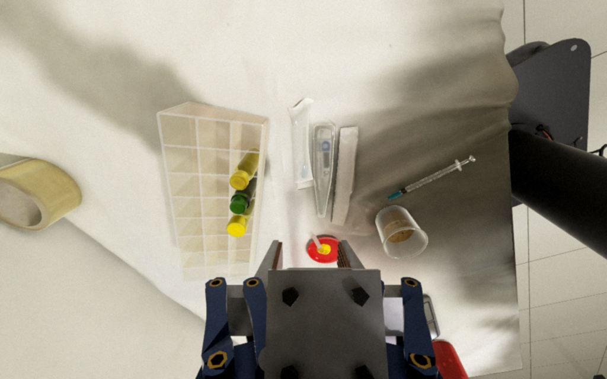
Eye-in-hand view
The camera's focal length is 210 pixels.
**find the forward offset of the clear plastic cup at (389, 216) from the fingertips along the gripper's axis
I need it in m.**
0.128 meters

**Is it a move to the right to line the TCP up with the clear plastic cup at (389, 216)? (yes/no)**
yes

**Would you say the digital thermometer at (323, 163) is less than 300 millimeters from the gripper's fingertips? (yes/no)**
yes

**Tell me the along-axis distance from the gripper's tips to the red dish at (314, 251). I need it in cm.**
18.2 centimeters

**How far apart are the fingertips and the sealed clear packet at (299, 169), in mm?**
131 millimeters

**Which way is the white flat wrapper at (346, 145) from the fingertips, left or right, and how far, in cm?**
right by 4.9 centimeters

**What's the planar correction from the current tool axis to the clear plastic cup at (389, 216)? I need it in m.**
right by 0.114 meters and down by 0.012 meters

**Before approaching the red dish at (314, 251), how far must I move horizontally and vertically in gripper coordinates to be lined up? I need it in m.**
right by 0.014 meters and down by 0.093 meters

